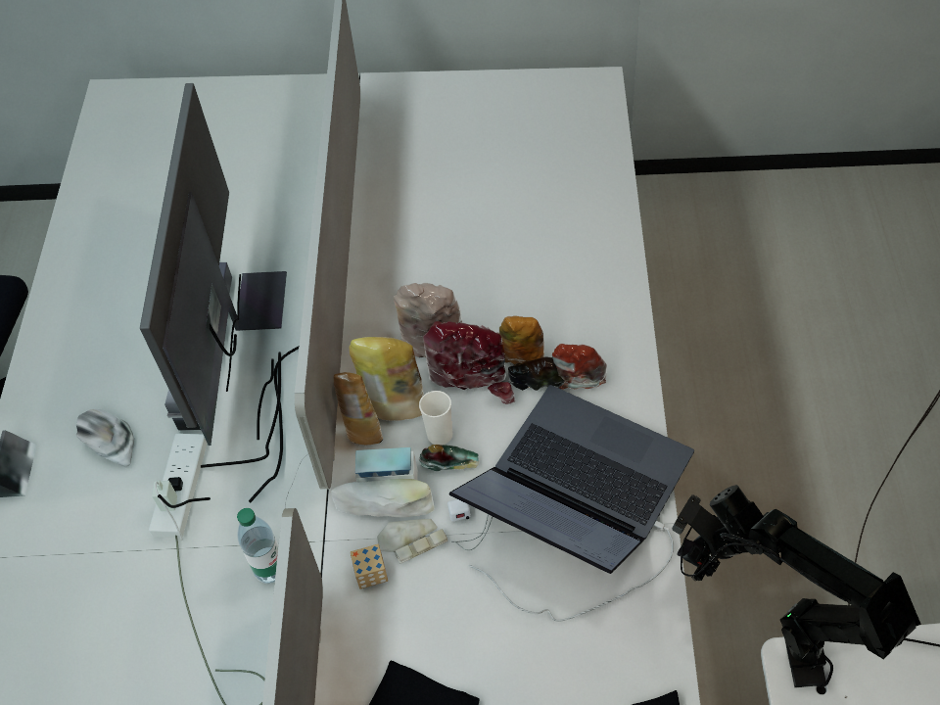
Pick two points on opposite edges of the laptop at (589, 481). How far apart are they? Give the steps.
Actual span ~ 34.8 cm
Edges: (510, 442), (658, 515)
Apparent span = sqrt((658 - 510)**2 + (515 - 442)**2) = 165 px
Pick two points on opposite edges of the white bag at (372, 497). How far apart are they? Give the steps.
Actual span ~ 20.1 cm
Edges: (331, 497), (432, 497)
Apparent span = 432 - 331 = 101 px
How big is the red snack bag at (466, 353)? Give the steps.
Actual span ~ 16.6 cm
Edges: (426, 356), (504, 352)
Apparent span = sqrt((504 - 426)**2 + (356 - 352)**2) = 78 px
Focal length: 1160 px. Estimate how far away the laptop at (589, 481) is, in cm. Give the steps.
Distance from the camera = focal length * actual span / apparent span = 1160 * 34.8 / 165 = 244.7 cm
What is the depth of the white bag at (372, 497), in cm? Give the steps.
Distance from the camera = focal length * actual span / apparent span = 1160 * 20.1 / 101 = 230.9 cm
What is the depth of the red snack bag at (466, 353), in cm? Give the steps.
Distance from the camera = focal length * actual span / apparent span = 1160 * 16.6 / 78 = 246.9 cm
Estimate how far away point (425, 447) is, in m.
2.385
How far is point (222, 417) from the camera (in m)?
2.473
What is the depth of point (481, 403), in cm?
251.3
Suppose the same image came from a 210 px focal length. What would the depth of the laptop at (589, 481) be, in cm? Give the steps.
Distance from the camera = focal length * actual span / apparent span = 210 * 34.8 / 165 = 44.3 cm
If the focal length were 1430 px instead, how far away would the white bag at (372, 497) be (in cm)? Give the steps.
Distance from the camera = focal length * actual span / apparent span = 1430 * 20.1 / 101 = 284.6 cm
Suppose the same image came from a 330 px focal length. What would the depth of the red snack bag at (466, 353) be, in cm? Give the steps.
Distance from the camera = focal length * actual span / apparent span = 330 * 16.6 / 78 = 70.2 cm
